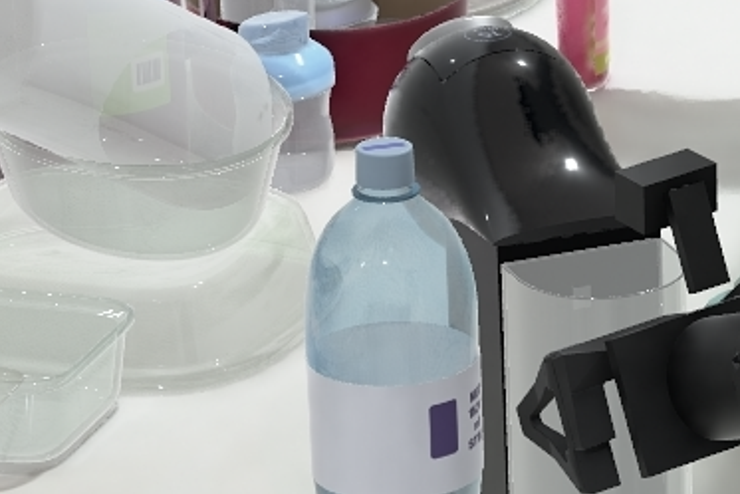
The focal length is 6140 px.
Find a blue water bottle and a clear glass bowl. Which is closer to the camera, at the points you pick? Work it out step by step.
Blue water bottle: at (399, 260), depth ≈ 293.3 cm
Clear glass bowl: at (181, 205), depth ≈ 342.2 cm
Compare the depths: 293.3 < 342.2
Answer: blue water bottle
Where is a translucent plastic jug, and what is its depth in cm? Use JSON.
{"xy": [4, 32], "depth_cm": 337.6}
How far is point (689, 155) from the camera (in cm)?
281.3
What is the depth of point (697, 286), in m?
2.791
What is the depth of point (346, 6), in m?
3.867
